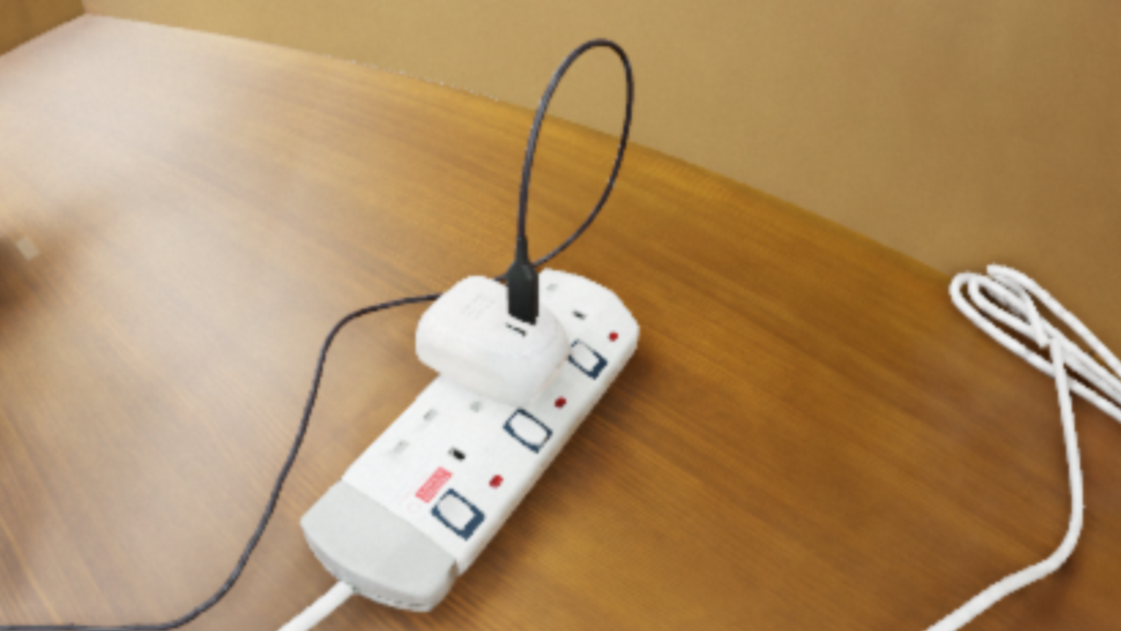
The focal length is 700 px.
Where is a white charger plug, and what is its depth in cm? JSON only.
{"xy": [477, 315], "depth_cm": 31.9}
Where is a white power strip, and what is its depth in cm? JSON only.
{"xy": [389, 534], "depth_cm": 28.1}
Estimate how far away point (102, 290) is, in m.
0.44
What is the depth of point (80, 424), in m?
0.36
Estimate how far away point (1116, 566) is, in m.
0.27
